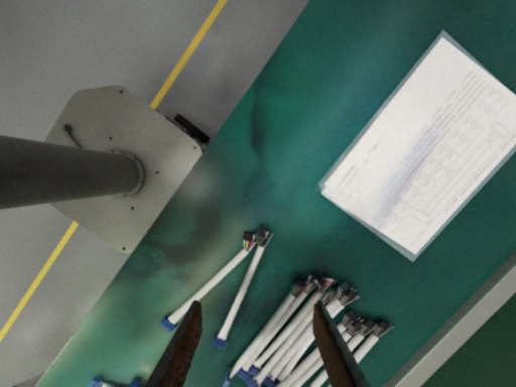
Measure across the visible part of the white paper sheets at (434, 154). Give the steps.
Physical size ~ 22.5 cm
Endpoints: (378, 108), (478, 190)
Size in pixels = sqrt((478 - 378)**2 + (190 - 108)**2) = 129 px
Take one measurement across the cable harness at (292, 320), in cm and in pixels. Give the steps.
Physical size ~ 23.3 cm
Endpoints: (249, 372), (329, 277)
Size in pixels = sqrt((329 - 249)**2 + (372 - 277)**2) = 124 px
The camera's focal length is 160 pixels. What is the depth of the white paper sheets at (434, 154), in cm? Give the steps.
Distance from the camera = focal length * physical size / size in pixels = 160 * 22.5 / 129 = 27.9 cm
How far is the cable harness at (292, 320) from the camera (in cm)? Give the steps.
Distance from the camera = focal length * physical size / size in pixels = 160 * 23.3 / 124 = 30.1 cm
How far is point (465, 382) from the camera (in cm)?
32.3
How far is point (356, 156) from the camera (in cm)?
25.6
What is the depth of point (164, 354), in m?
0.083
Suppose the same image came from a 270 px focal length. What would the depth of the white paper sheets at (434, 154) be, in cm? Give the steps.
Distance from the camera = focal length * physical size / size in pixels = 270 * 22.5 / 129 = 47.1 cm
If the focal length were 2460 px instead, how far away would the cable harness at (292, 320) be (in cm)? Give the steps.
Distance from the camera = focal length * physical size / size in pixels = 2460 * 23.3 / 124 = 462.2 cm
